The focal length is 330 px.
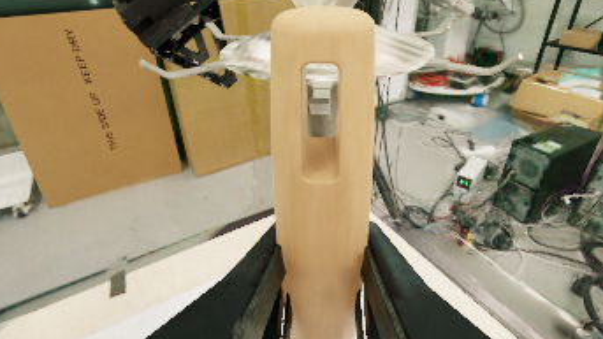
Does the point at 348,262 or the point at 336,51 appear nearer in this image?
the point at 336,51

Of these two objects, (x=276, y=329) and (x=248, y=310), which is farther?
(x=276, y=329)

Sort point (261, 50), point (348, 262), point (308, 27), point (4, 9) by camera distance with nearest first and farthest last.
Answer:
point (308, 27)
point (348, 262)
point (261, 50)
point (4, 9)

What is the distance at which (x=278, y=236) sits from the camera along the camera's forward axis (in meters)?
0.080

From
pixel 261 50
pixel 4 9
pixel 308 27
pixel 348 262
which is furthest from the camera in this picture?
pixel 4 9

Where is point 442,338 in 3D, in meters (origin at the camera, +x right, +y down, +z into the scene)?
(0.020, 0.024, 0.050)

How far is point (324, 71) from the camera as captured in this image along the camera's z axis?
100mm

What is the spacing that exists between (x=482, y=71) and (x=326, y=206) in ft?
0.238

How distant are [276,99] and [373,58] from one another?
0.059 ft

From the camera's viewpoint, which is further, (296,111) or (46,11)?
(46,11)

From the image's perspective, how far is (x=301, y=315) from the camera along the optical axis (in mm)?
92

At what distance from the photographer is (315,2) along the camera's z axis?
4.38 inches

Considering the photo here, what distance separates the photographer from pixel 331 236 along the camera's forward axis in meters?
0.071

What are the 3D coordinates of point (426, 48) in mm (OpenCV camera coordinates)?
(47, -46, 122)

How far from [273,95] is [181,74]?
0.214 feet

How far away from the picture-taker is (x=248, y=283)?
0.213ft

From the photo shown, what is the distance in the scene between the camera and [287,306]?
89 mm

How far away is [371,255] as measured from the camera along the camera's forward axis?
0.076m

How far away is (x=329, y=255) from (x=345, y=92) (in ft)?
0.125

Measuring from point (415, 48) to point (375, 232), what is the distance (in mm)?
71

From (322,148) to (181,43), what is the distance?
0.828 ft

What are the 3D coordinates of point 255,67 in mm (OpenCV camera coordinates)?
(-15, -34, 108)

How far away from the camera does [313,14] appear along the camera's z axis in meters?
0.050
